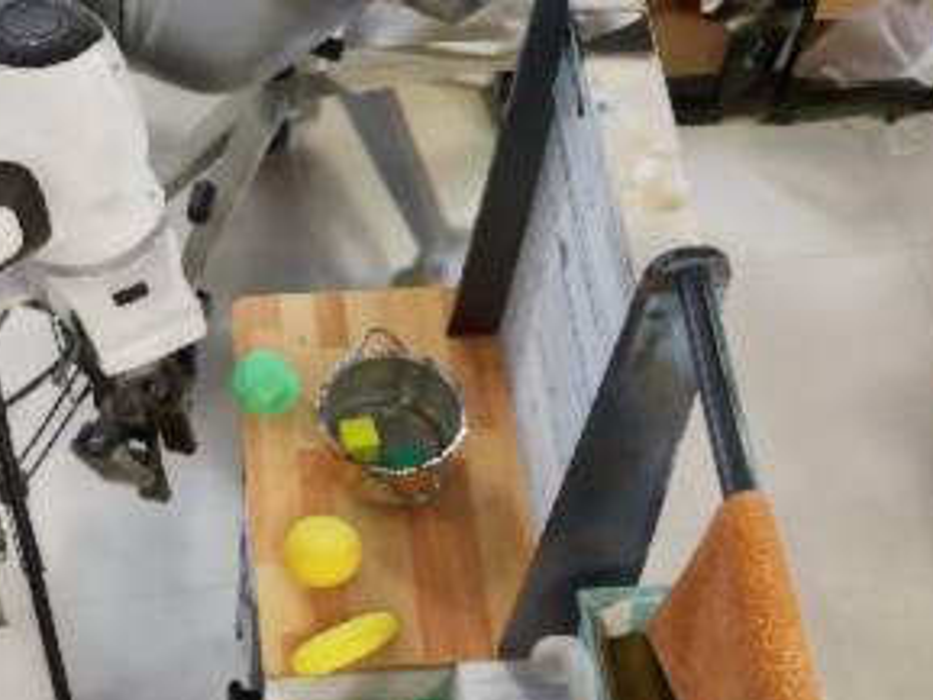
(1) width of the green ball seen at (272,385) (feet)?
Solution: 0.2 feet
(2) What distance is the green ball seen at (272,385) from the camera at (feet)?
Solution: 5.5 feet
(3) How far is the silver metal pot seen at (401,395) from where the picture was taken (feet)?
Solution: 5.7 feet
